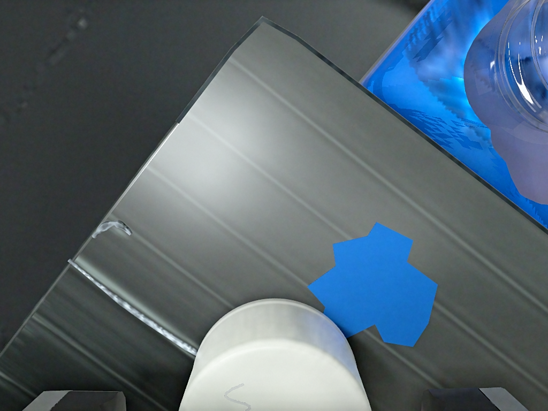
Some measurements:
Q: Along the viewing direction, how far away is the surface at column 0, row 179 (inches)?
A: 10.2 inches
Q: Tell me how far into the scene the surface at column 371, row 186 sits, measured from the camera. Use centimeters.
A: 10.3 centimeters
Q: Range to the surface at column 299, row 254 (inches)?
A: 4.1 inches
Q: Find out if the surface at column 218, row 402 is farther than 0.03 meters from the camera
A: yes
